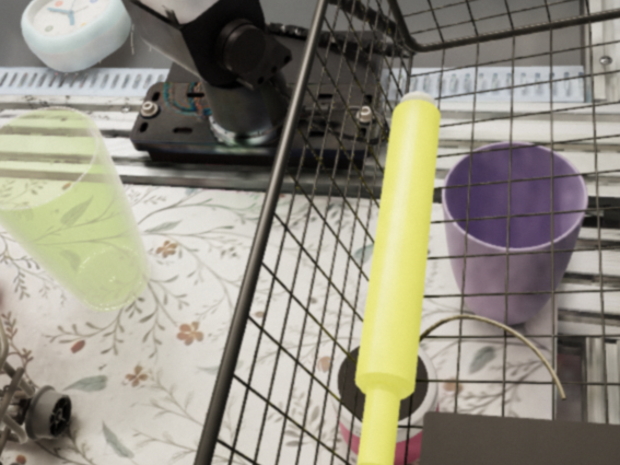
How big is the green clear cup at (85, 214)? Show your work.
Physical span ~ 14.9 cm
Opposite edges: (2, 124), (147, 282)
Span in the image = sqrt((147 - 2)**2 + (282 - 124)**2) = 214 px
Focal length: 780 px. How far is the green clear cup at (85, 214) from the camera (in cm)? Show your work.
Depth = focal length * physical span / span in the image = 780 * 14.9 / 214 = 54.3 cm
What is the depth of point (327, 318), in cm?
53.1
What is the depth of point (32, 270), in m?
0.606
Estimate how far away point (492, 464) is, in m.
0.182
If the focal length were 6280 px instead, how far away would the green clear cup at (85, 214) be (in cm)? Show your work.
Depth = focal length * physical span / span in the image = 6280 * 14.9 / 214 = 437.3 cm
